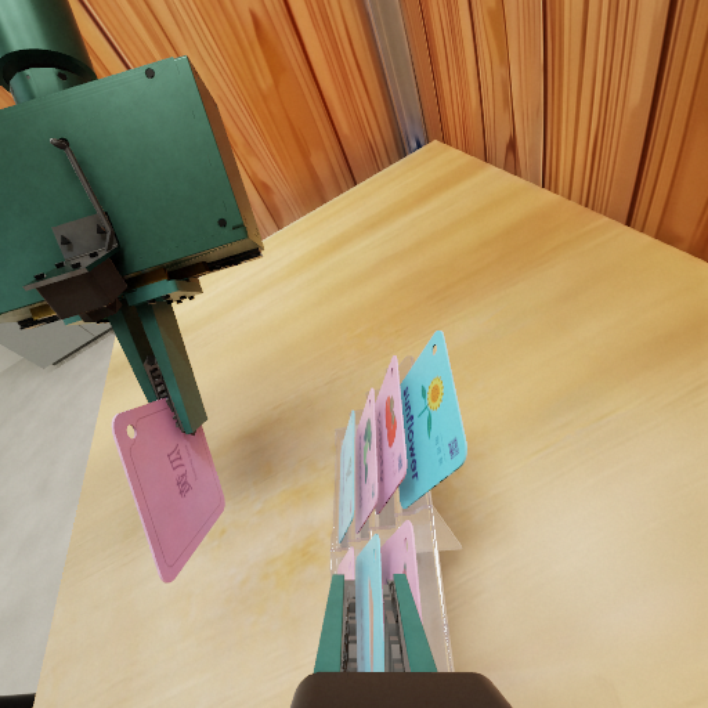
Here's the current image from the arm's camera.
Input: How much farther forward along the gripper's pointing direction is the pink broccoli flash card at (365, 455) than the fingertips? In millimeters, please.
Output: ~132 mm.
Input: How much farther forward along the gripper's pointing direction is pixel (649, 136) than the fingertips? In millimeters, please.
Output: ~197 mm.
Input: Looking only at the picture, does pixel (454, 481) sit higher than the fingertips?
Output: Yes.
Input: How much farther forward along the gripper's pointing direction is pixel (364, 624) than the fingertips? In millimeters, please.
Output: ~84 mm.
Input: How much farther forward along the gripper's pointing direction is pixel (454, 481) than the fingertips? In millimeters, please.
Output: ~171 mm.
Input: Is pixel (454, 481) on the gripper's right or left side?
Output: Right.
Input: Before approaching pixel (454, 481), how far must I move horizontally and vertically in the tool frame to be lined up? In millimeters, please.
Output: 76 mm to the right, 19 mm down.
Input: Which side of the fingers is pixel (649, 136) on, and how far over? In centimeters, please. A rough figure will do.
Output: 25 cm to the right.
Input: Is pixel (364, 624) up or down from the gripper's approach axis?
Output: Down.
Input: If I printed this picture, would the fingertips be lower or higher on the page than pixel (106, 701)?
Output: Higher.
